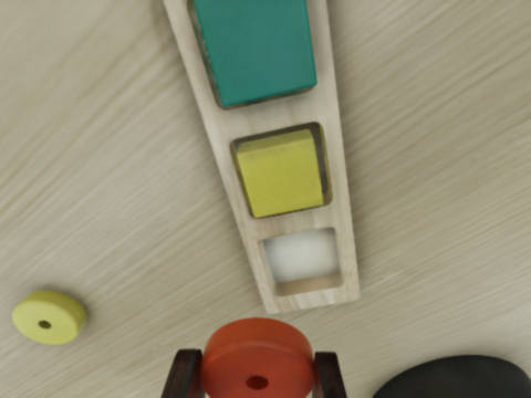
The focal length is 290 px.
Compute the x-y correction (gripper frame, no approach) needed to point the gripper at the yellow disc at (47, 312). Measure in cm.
12.5 centimeters to the left, 3.8 centimeters down

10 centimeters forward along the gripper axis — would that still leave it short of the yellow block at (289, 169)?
no

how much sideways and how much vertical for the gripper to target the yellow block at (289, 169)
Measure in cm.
1.2 centimeters to the right, 5.2 centimeters up

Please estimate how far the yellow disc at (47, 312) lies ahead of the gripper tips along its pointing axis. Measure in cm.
5.6 centimeters

